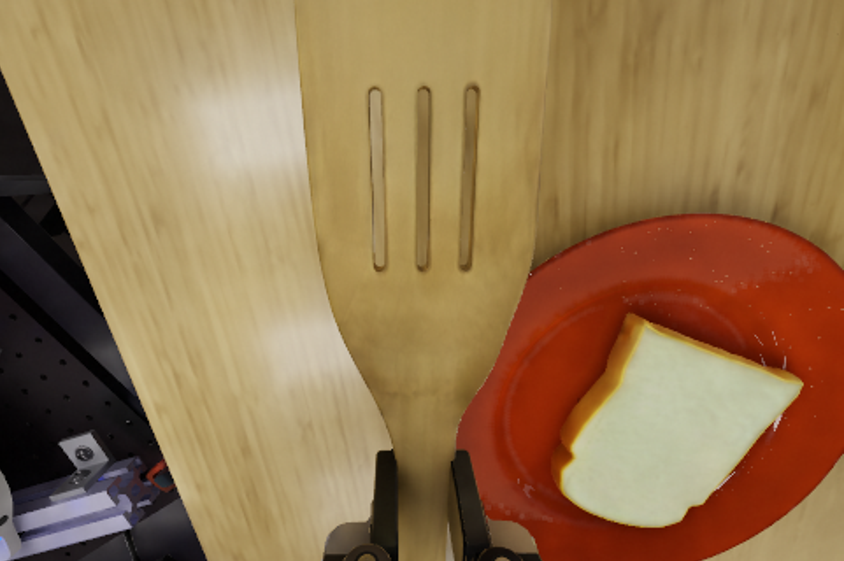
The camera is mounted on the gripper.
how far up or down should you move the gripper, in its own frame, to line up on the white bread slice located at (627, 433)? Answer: down 5.4 centimetres
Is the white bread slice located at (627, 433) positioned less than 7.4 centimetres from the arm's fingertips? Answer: nope
